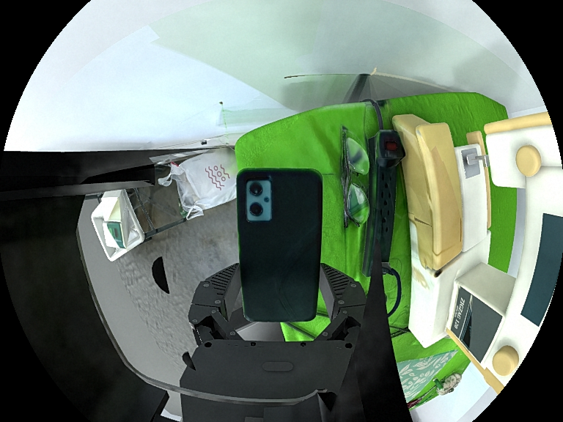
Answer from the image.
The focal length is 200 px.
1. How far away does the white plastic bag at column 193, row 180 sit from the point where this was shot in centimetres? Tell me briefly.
Maybe 86.1 cm.
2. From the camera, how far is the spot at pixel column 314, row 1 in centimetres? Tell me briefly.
13.3 cm, roughly.
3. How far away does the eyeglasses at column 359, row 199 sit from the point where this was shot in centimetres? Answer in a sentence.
I'd estimate 28.0 cm.
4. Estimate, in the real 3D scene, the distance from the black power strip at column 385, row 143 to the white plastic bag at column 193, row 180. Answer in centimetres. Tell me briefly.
Around 84.0 cm, point to point.
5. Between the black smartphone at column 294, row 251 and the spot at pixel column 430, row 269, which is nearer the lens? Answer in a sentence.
I'd say the black smartphone at column 294, row 251.
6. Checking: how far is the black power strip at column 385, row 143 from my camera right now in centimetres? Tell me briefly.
Roughly 24.8 cm from the viewpoint.
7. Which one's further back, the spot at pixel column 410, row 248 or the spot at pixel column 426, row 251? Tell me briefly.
Farther: the spot at pixel column 410, row 248
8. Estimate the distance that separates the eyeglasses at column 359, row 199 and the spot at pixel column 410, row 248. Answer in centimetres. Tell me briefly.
approx 15.2 cm
